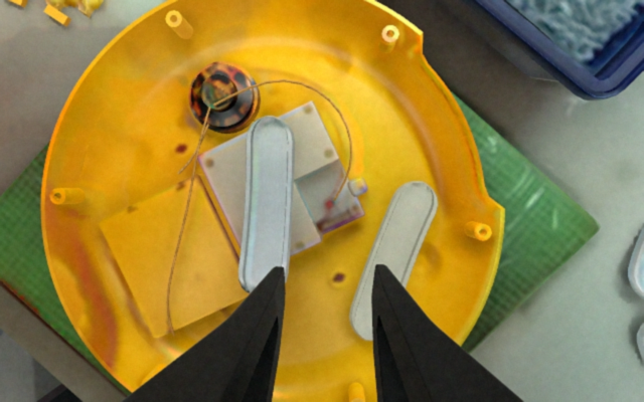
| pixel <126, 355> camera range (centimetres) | 17 |
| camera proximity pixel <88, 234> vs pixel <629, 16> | pixel <629, 16> |
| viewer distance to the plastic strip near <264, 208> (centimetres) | 16 |
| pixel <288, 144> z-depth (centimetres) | 15 |
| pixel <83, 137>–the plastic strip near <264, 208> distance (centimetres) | 9 |
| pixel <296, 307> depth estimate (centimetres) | 18 |
